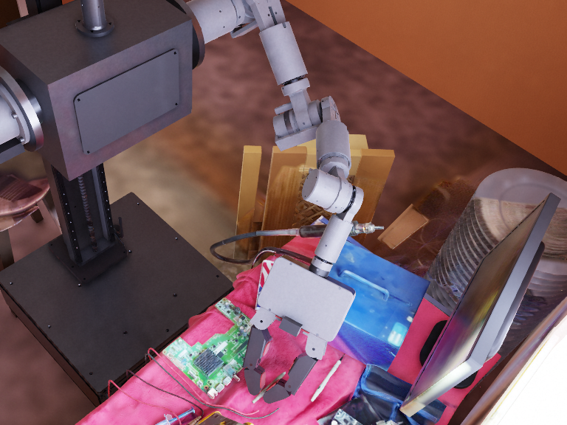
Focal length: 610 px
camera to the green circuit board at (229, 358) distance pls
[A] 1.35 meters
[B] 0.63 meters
A
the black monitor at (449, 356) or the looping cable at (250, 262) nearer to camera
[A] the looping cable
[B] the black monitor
B
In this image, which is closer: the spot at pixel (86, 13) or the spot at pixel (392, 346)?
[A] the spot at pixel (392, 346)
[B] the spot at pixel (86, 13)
B
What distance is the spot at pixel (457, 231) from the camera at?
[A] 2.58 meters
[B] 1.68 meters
B
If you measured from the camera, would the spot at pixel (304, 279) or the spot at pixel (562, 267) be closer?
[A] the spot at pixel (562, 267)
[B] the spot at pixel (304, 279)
B
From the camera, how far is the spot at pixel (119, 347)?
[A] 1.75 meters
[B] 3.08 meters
A
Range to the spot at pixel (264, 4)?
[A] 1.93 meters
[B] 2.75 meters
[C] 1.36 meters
C
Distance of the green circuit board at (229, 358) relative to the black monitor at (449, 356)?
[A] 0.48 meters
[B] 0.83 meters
A
